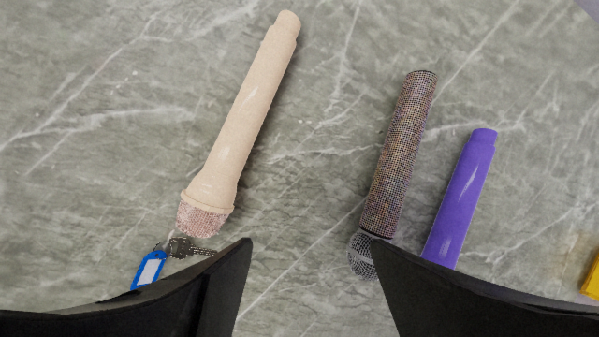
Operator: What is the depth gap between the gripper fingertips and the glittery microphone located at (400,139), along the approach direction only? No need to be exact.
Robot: 5 inches in the pointing direction.
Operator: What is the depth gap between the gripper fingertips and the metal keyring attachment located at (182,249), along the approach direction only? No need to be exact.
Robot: 2 inches in the pointing direction.
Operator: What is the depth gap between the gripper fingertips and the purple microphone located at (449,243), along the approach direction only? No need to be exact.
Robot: 2 inches in the pointing direction.
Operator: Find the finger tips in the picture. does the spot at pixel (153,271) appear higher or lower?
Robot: The spot at pixel (153,271) is lower in the picture.
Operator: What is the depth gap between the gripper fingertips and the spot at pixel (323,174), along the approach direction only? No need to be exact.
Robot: 4 inches in the pointing direction.
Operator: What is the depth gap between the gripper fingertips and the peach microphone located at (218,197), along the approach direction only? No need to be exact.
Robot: 2 inches in the pointing direction.
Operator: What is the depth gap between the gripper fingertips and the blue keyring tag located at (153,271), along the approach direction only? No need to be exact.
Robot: 1 inch in the pointing direction.
